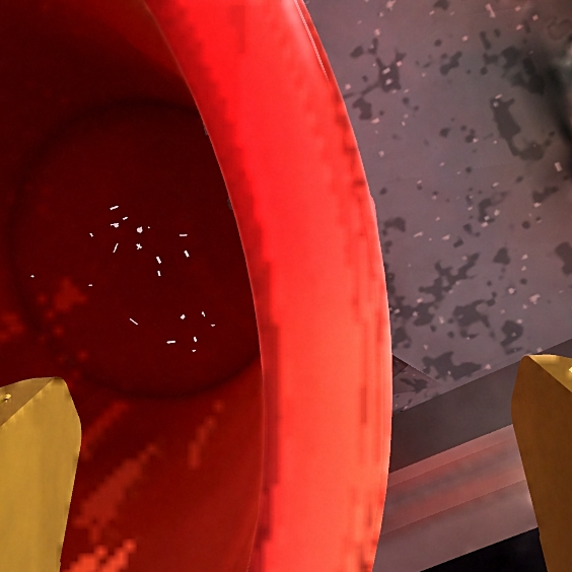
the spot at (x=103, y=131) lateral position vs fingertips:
left: 13.2cm
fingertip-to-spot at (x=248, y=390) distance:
25.8cm
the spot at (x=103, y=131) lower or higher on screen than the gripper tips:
higher
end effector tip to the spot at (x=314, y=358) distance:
0.9cm
